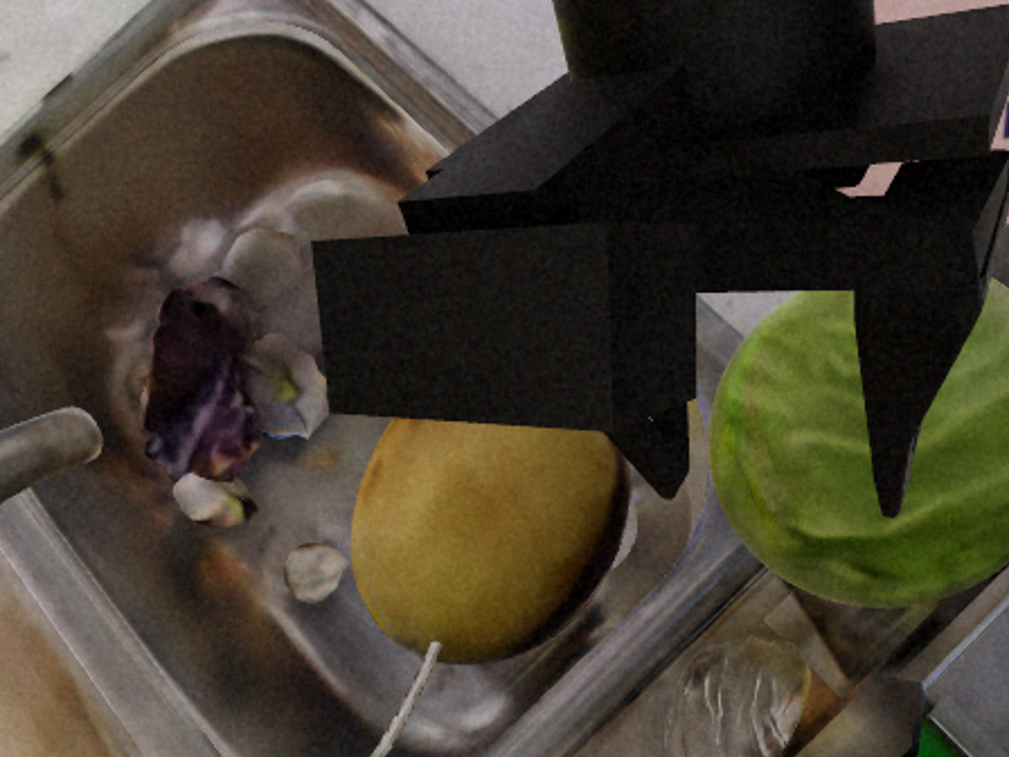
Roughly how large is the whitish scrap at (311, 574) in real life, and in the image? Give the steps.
Real size ≈ 4.3 cm
Edges: (299, 599), (326, 545)
Apparent size = √((326 - 299)² + (599 - 545)²) = 60 px
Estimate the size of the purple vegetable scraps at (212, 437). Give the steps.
Real size ≈ 8.3 cm
Edges: (166, 474), (254, 405)
Apparent size = √((254 - 166)² + (474 - 405)²) = 112 px
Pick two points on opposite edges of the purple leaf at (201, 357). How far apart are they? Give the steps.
Real size ≈ 6.9 cm
Edges: (150, 346), (242, 366)
Apparent size = √((242 - 150)² + (366 - 346)²) = 94 px
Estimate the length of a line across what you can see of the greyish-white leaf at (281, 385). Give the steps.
Real size ≈ 8.7 cm
Edges: (259, 340), (308, 437)
Apparent size = √((308 - 259)² + (437 - 340)²) = 109 px
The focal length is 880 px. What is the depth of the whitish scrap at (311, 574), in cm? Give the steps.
Depth = focal length × real size / apparent size = 880 × 4.3 / 60 = 63.1 cm
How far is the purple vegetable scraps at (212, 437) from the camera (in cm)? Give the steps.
Depth = focal length × real size / apparent size = 880 × 8.3 / 112 = 65.2 cm
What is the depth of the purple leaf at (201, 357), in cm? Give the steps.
Depth = focal length × real size / apparent size = 880 × 6.9 / 94 = 64.6 cm
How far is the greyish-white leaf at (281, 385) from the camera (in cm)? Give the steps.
Depth = focal length × real size / apparent size = 880 × 8.7 / 109 = 70.2 cm
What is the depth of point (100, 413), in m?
0.658
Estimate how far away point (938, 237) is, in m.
0.141
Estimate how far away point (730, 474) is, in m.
0.340
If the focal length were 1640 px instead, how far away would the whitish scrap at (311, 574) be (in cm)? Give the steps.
Depth = focal length × real size / apparent size = 1640 × 4.3 / 60 = 117.5 cm
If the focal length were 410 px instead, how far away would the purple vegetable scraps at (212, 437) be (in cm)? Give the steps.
Depth = focal length × real size / apparent size = 410 × 8.3 / 112 = 30.4 cm
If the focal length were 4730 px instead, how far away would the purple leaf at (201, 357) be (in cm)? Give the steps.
Depth = focal length × real size / apparent size = 4730 × 6.9 / 94 = 347.2 cm
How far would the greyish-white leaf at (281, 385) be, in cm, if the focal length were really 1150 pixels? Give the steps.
Depth = focal length × real size / apparent size = 1150 × 8.7 / 109 = 91.8 cm
